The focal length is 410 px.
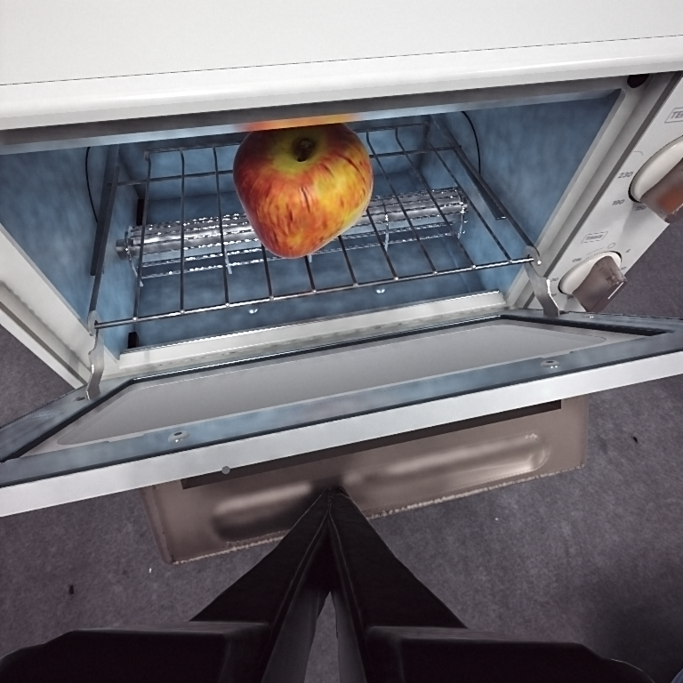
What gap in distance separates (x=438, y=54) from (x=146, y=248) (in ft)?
0.741

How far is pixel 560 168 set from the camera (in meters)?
0.220

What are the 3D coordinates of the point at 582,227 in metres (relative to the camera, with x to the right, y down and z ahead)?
(0.131, -0.062, 0.222)

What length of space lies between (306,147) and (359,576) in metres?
0.185

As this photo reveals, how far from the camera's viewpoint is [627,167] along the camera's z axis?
0.193 m

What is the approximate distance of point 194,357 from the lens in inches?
10.28

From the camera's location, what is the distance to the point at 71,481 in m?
0.104

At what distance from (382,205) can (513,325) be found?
0.133m

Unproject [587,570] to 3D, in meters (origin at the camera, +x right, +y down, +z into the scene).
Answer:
(0.142, 0.132, 0.237)

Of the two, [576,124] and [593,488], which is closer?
[576,124]

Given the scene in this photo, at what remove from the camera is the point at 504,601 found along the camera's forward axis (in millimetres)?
227

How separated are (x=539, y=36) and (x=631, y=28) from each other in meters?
0.040

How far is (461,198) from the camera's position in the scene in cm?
31.6

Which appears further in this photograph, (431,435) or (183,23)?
(183,23)

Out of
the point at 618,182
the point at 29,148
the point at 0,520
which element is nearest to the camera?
the point at 29,148

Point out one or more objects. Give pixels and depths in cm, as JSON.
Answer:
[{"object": "oven wire rack", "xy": [510, 261], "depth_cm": 23.3}, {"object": "apple", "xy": [319, 187], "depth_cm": 18.7}]

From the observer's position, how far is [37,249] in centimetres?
18.9

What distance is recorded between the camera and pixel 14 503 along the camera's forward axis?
10.2cm
